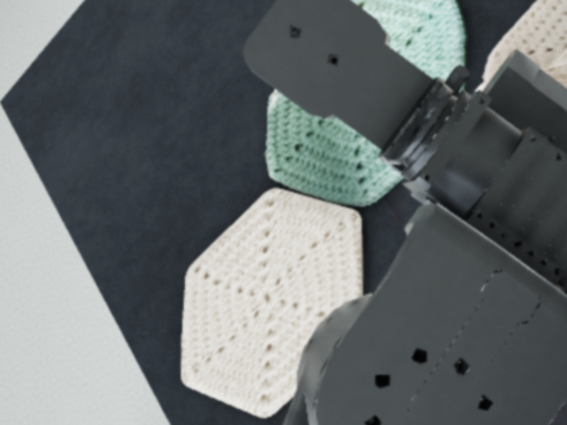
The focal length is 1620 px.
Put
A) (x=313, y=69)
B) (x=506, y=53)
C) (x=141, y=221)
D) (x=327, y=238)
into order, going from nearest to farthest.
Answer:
1. (x=313, y=69)
2. (x=506, y=53)
3. (x=327, y=238)
4. (x=141, y=221)

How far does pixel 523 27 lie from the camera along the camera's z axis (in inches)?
39.56

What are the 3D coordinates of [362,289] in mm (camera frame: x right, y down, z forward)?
(52, 50, 1054)

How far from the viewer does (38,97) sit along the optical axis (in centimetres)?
135.4

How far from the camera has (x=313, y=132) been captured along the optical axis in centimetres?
113.4

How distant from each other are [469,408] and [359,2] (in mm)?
648

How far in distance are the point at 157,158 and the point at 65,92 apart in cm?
14.2

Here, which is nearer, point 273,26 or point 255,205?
point 273,26

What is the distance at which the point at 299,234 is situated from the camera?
1105mm

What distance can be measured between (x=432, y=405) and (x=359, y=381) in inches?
1.03

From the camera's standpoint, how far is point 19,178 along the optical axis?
2.56 m

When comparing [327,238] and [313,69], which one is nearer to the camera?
[313,69]

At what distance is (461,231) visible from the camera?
553 mm

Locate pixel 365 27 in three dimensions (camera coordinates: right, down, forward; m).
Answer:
(0.034, -0.076, 0.668)

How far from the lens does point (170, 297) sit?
116.5cm

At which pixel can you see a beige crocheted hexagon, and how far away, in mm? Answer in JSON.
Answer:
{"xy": [288, 235], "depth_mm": 1110}

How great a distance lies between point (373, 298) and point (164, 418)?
1646mm

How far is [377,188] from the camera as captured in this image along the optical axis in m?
1.08
